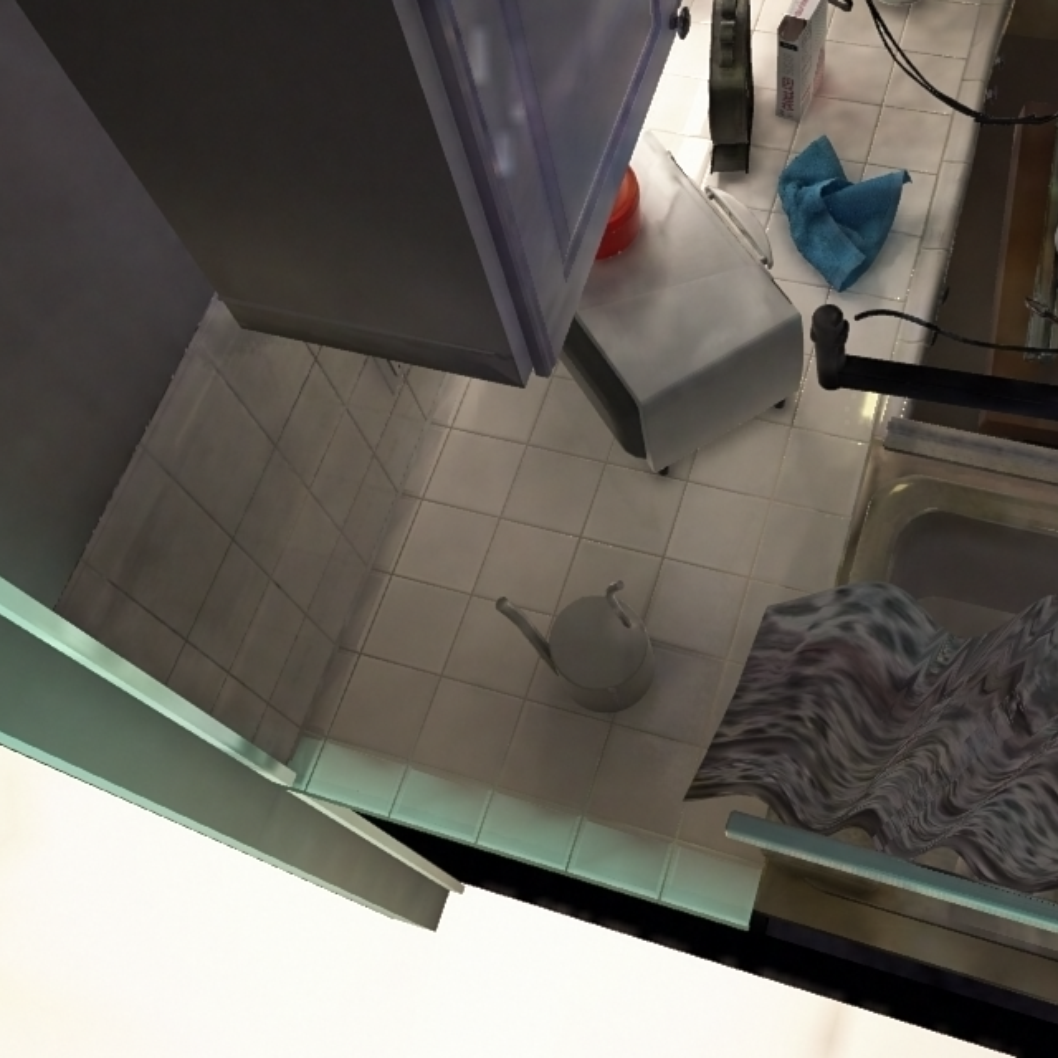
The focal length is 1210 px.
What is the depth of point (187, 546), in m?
1.154
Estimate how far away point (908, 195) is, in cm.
171.8
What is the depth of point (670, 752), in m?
1.425
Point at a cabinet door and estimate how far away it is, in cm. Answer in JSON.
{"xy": [557, 182], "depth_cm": 98.1}
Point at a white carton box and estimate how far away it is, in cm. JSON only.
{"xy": [809, 43], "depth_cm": 169.0}
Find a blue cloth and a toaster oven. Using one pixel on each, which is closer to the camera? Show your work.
Blue cloth: pixel (837, 219), depth ≈ 167.8 cm
Toaster oven: pixel (676, 362), depth ≈ 141.4 cm
Comparison: 141.4 < 167.8
Closer: toaster oven
